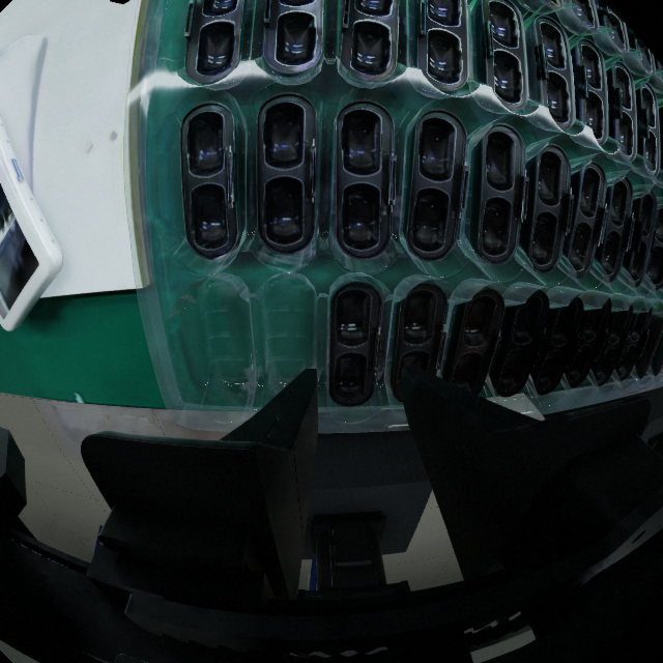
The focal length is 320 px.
Comparing distances from the fingertips to the surface at <33, 174> and to the surface at <75, 205>, the shorter one belongs to the surface at <75, 205>.
Relative to my fingers, the surface at <87, 267> is on my left.
In the eye-in-hand camera, the up/down gap between the gripper's aim and the surface at <87, 267> is 4.2 centimeters up.
Moving straight along its axis, the tool tip reaches the level of the surface at <87, 267> after 3.8 centimeters.
